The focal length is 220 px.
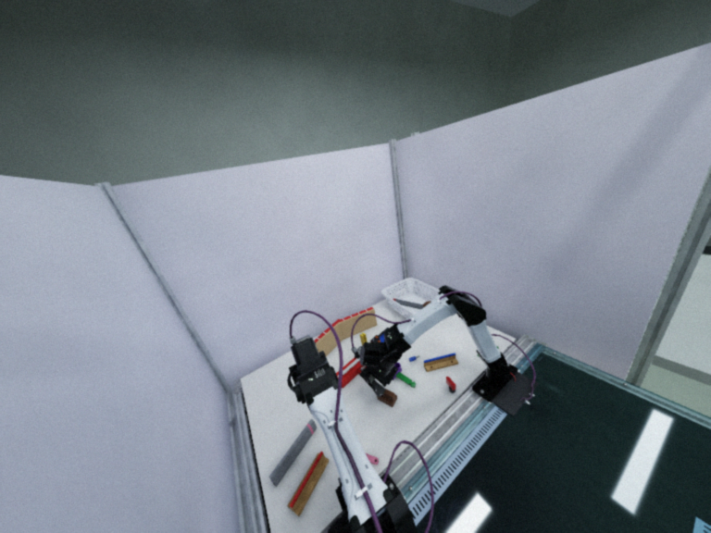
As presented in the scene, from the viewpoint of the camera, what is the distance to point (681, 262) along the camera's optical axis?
0.68 metres

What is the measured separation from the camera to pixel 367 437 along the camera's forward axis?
75.7cm

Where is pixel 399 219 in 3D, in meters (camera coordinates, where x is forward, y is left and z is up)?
(1.407, -0.275, 0.292)

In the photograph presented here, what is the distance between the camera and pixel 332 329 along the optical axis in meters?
0.45

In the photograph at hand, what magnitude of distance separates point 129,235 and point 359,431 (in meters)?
1.04

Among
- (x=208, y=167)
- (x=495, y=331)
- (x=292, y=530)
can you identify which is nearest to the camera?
(x=292, y=530)

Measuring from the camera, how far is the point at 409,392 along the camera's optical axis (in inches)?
34.39

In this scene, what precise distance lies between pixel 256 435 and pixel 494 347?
905mm

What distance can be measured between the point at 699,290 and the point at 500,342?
103.6 centimetres

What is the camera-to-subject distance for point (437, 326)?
1.18 metres

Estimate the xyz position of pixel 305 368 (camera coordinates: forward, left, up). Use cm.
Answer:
(49.8, 11.0, -22.7)

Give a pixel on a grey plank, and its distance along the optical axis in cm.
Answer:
(278, 474), 67.9 cm

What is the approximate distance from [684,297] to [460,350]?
3.619 feet

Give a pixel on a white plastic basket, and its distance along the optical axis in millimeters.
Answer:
(400, 310), 1286 millimeters

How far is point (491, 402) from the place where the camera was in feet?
2.60

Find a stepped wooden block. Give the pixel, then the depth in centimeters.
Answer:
(298, 500), 62.2 centimeters

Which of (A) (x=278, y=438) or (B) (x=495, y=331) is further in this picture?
(B) (x=495, y=331)

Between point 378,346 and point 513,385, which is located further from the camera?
point 513,385

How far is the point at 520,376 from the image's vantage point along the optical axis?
2.782 ft

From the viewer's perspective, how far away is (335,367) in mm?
1051
